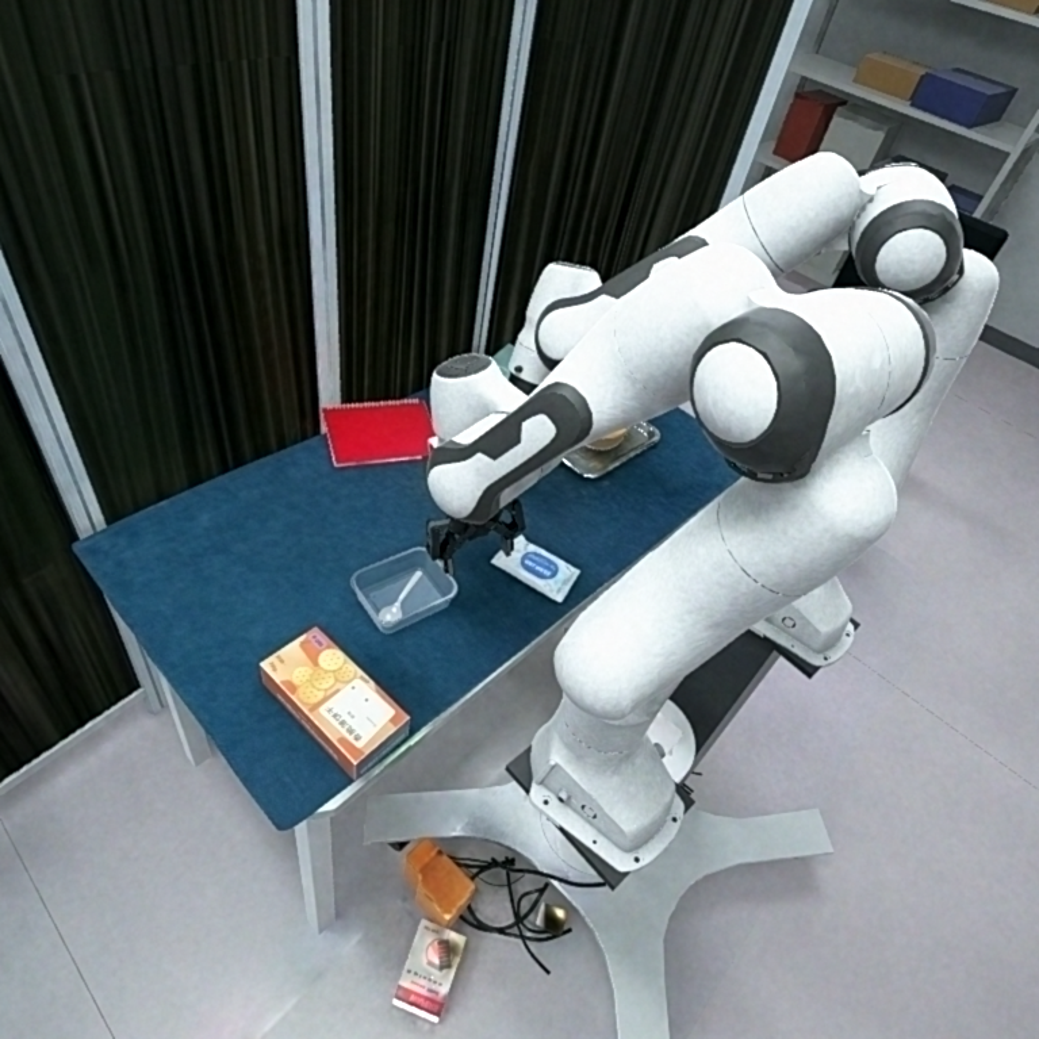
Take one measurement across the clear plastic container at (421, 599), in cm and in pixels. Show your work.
Physical size ≈ 11.3 cm
Edges: (391, 557), (420, 619)
Apparent size = √((420 - 391)² + (619 - 557)²) = 68 px
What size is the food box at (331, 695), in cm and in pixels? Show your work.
Physical size ≈ 20.5 cm
Edges: (285, 646), (386, 754)
Apparent size = √((386 - 285)² + (754 - 646)²) = 148 px
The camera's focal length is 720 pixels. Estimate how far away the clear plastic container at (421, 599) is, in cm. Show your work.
Depth = focal length · physical size / apparent size = 720 · 11.3 / 68 = 119.6 cm
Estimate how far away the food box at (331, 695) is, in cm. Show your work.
Depth = focal length · physical size / apparent size = 720 · 20.5 / 148 = 99.7 cm
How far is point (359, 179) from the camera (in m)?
1.278
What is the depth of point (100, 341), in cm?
108.4
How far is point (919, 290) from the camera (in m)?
0.787
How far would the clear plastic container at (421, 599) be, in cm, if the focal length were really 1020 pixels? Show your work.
Depth = focal length · physical size / apparent size = 1020 · 11.3 / 68 = 169.5 cm
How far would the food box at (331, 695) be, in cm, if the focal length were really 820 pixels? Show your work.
Depth = focal length · physical size / apparent size = 820 · 20.5 / 148 = 113.6 cm
